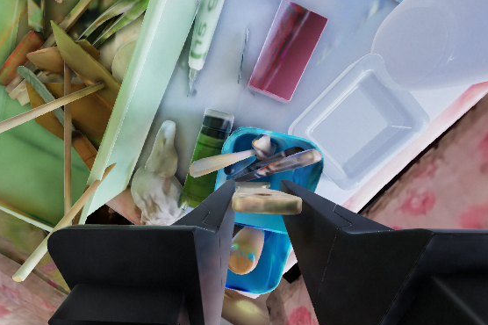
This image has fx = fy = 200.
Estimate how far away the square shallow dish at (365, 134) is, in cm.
25.0
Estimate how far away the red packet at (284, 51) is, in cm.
22.9
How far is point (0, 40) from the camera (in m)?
0.25
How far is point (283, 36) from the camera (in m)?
0.22
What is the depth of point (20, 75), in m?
0.26
